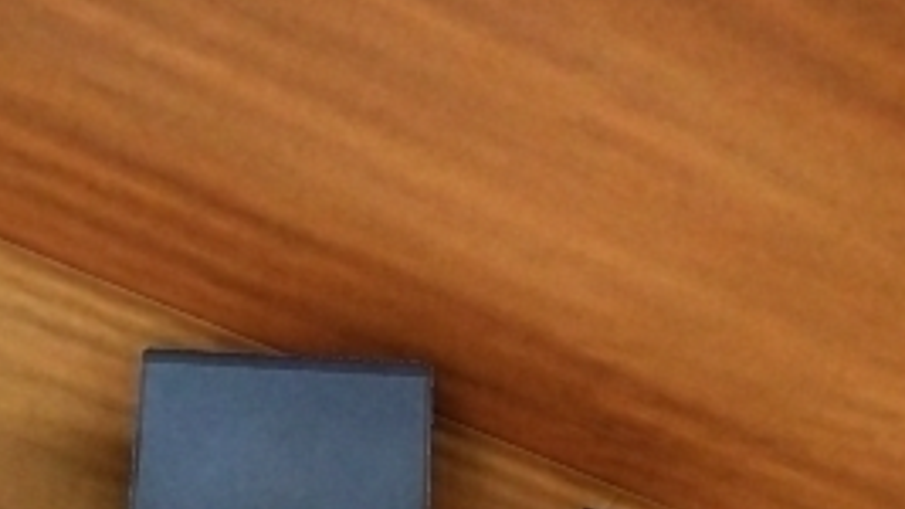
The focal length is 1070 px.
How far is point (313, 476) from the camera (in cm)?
10.3
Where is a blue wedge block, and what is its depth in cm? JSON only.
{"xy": [327, 449], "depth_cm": 10.4}
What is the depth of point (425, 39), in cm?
9.1
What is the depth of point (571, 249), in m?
0.101
